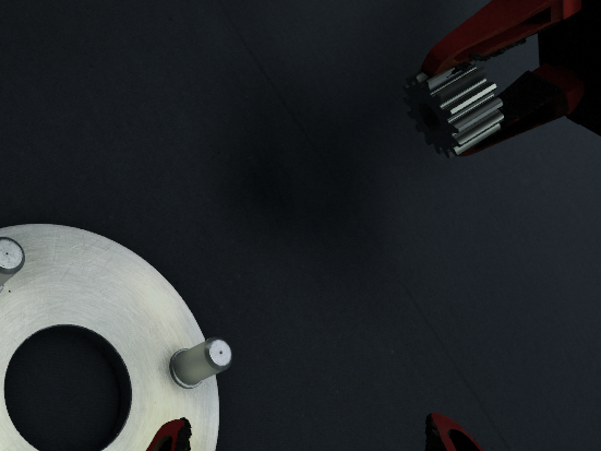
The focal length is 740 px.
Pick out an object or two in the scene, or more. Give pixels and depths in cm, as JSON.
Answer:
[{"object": "metal planetary gear", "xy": [435, 110], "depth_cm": 32.7}]

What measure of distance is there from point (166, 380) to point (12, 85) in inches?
5.77

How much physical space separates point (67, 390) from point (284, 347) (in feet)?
0.389

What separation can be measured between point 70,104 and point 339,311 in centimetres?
17.9

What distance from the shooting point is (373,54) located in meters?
0.552

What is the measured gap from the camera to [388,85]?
548mm

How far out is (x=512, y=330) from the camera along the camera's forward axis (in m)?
0.527

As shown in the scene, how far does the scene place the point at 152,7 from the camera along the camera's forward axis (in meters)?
0.410

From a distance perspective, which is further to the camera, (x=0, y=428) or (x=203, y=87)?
(x=203, y=87)

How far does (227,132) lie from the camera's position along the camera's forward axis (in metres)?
0.411

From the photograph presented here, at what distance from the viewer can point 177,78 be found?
0.401m

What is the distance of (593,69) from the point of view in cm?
35.0

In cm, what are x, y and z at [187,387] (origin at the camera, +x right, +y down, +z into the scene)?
(-4.8, 6.9, 31.6)

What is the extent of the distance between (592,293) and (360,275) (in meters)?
0.296

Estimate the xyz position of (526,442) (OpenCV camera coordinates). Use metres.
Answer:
(0.147, 0.141, 0.483)

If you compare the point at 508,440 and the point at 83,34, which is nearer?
the point at 83,34

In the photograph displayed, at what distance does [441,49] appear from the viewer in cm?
32.3

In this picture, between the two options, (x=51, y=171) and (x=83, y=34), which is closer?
(x=51, y=171)
